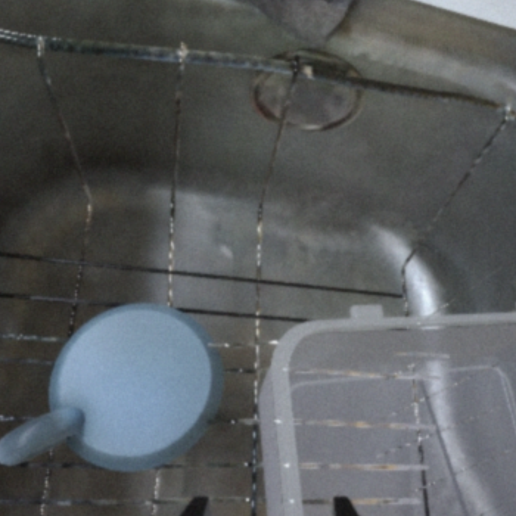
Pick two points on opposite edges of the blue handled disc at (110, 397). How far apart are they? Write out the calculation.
Actual size ≈ 7.5 cm
Opposite edges: (107, 468), (115, 308)
Size in pixels = sqrt((115 - 107)^2 + (468 - 308)^2) = 160 px
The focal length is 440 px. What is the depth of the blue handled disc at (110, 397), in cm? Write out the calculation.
Distance = focal length * actual size / size in pixels = 440 * 7.5 / 160 = 20.6 cm
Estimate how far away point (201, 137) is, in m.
0.310
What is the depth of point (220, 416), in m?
0.326
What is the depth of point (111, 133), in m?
0.303
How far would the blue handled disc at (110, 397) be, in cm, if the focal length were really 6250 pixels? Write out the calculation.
Distance = focal length * actual size / size in pixels = 6250 * 7.5 / 160 = 293.0 cm
